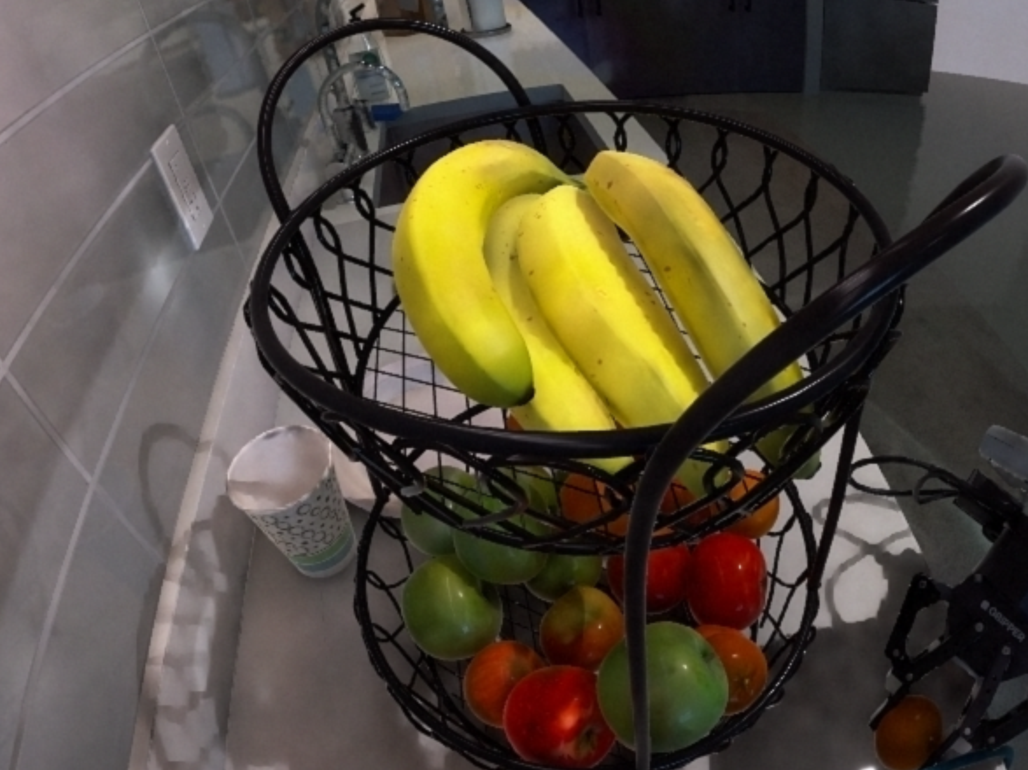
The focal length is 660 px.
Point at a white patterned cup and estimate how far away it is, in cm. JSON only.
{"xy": [293, 468], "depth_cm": 55.1}
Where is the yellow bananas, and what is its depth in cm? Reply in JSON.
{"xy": [577, 315], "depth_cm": 23.2}
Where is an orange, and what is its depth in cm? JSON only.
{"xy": [909, 741], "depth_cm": 32.9}
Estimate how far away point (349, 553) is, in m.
0.562
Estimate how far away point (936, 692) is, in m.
0.386
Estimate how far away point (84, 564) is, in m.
0.369
